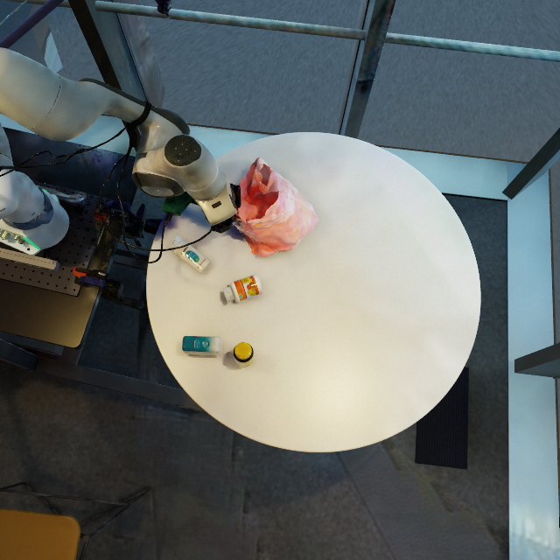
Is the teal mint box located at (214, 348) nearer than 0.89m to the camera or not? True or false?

False

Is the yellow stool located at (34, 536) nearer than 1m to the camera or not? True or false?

False

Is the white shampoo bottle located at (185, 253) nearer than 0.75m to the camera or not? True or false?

False

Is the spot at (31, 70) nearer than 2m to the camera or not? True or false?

True

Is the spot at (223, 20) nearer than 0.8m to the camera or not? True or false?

False

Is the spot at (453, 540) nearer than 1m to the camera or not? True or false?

False

